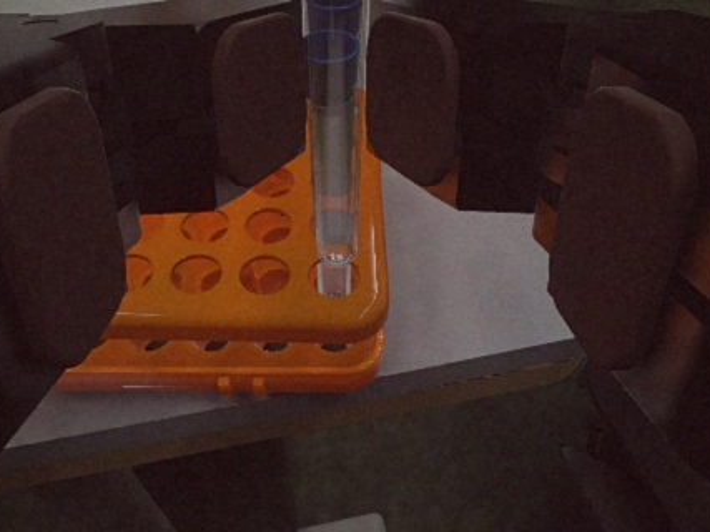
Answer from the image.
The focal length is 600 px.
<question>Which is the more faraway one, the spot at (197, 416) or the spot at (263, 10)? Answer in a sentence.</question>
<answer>In this photo, of the spot at (197, 416) and the spot at (263, 10), the more distant one is the spot at (197, 416).</answer>
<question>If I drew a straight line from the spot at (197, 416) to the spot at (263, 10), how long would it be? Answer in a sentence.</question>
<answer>The actual distance between the spot at (197, 416) and the spot at (263, 10) is close to 14.9 cm.</answer>
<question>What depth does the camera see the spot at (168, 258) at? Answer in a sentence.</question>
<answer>The picture puts the spot at (168, 258) at a depth of 19.5 cm.</answer>
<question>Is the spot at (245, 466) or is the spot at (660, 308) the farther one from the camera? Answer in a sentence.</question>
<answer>Given the spot at (245, 466) and the spot at (660, 308), the farther one from the lens is the spot at (245, 466).</answer>
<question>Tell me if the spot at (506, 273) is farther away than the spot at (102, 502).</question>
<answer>no</answer>
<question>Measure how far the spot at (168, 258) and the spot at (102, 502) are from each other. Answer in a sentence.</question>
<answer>The spot at (168, 258) and the spot at (102, 502) sit about 32.8 cm from each other.</answer>
